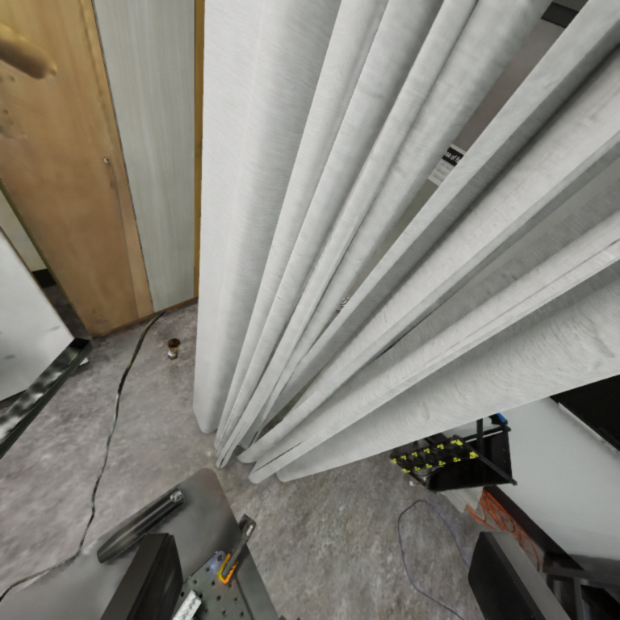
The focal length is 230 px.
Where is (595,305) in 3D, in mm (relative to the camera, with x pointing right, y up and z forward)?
(293, 5, 241)

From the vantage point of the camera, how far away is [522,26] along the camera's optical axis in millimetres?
177

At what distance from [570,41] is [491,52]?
0.042 m

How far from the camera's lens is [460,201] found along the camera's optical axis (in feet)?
0.966

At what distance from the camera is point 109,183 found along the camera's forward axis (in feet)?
3.243

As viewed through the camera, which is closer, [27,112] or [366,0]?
[366,0]

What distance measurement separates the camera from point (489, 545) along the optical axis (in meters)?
0.062

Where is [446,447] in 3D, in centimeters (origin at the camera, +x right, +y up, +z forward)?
(82.2, -83.2, 142.0)

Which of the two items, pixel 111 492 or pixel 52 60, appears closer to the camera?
pixel 52 60

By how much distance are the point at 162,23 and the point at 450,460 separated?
240.9 centimetres

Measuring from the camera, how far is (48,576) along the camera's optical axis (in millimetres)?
431

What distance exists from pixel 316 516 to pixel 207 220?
5.549 feet

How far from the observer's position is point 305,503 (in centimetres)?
141.8

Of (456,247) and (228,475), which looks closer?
(456,247)

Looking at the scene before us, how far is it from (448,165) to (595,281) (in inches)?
61.43

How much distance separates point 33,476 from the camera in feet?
3.669

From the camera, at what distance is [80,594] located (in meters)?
0.431
